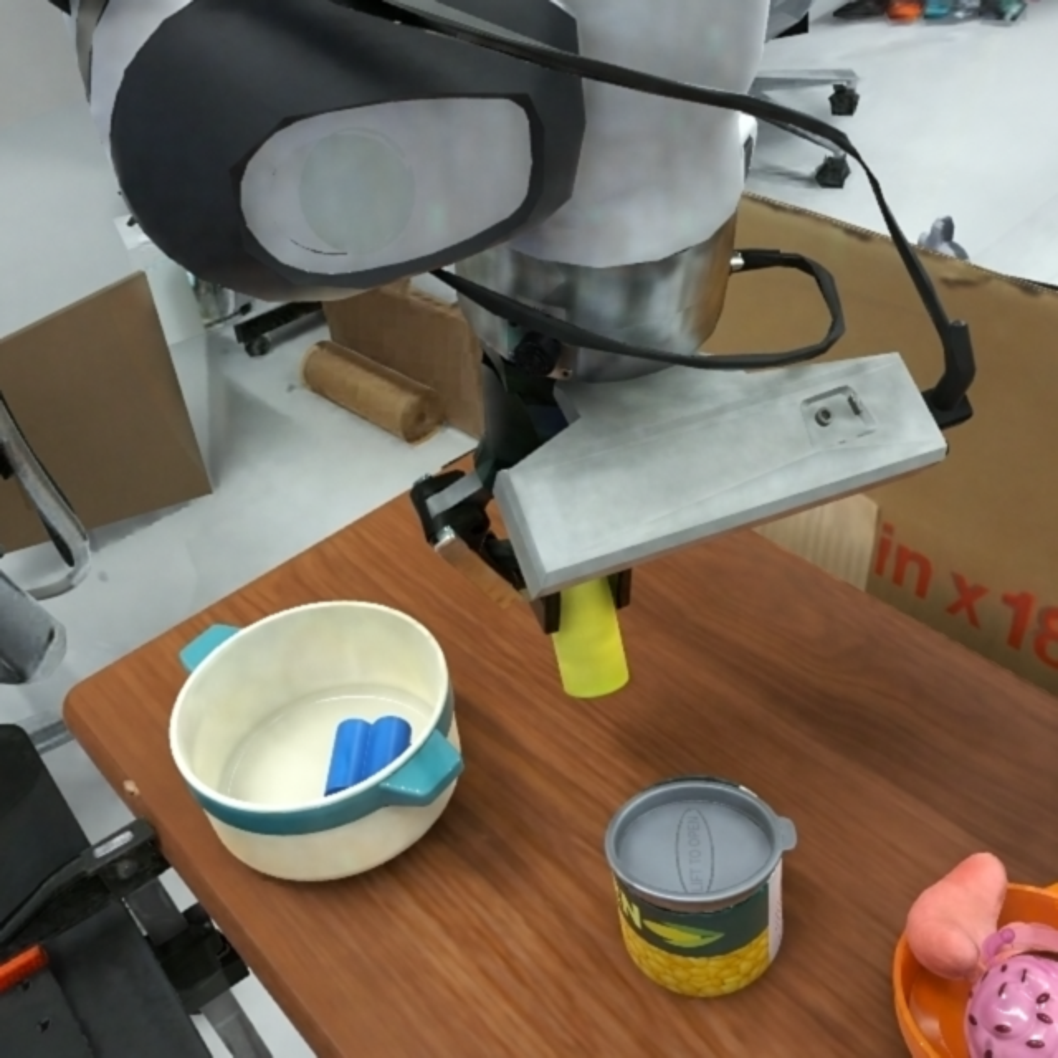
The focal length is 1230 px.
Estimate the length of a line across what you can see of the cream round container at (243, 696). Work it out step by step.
Physical size ≈ 11.8 cm
Opposite edges: (180, 773), (454, 712)
Size in pixels = √((454 − 180)² + (773 − 712)²) = 281 px
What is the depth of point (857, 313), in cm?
61.8
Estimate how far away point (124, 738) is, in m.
0.629
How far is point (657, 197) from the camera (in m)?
0.335
